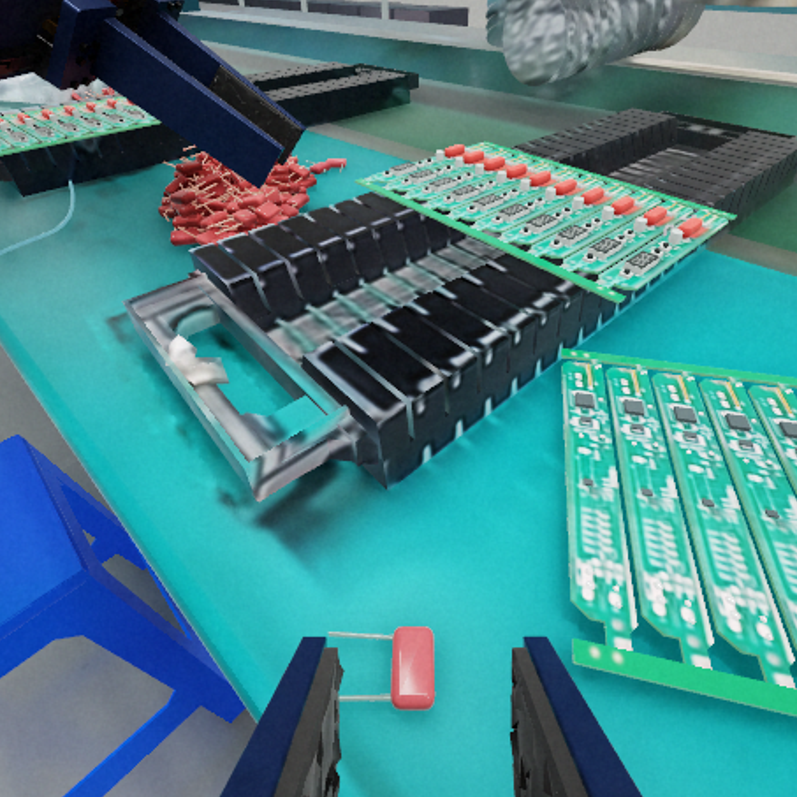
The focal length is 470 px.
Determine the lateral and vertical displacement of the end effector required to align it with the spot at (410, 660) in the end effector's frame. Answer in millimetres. Left 3 mm and down 13 mm
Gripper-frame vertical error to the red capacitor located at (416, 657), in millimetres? Down 12 mm
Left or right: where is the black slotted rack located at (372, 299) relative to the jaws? Left
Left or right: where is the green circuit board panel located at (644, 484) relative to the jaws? Right
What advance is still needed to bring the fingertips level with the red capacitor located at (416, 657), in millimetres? 41 mm
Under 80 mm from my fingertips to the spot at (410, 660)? Yes
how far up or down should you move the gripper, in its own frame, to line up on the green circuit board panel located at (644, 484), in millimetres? Up 20 mm
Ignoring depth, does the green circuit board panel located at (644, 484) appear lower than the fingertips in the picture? No
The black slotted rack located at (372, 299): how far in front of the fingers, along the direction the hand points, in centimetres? 14.1 cm
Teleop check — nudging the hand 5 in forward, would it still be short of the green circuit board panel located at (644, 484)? No
